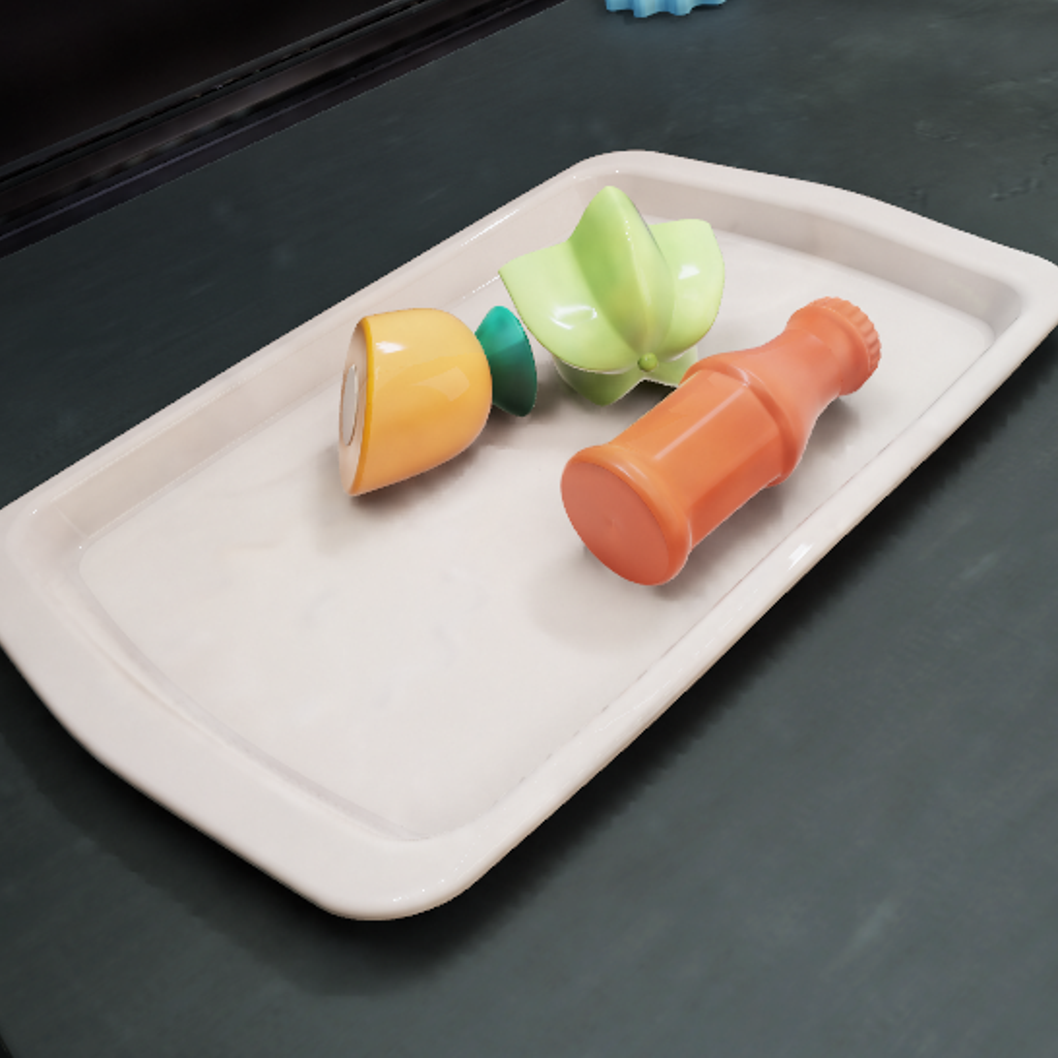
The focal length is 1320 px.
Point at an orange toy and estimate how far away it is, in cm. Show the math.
Pixel: (400, 369)
Opposite edges: (339, 403), (536, 398)
Size in pixels = √((536 − 339)² + (403 − 398)²) = 197 px
Real size ≈ 4.2 cm
Distance from the camera = focal length × real size ÷ size in pixels = 1320 × 4.2 ÷ 197 = 28.1 cm
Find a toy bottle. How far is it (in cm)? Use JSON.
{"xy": [737, 442], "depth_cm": 24.7}
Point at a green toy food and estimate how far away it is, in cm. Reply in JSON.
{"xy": [605, 334], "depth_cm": 27.9}
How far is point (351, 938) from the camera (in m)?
0.203
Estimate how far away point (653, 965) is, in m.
0.193
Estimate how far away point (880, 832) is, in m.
0.206
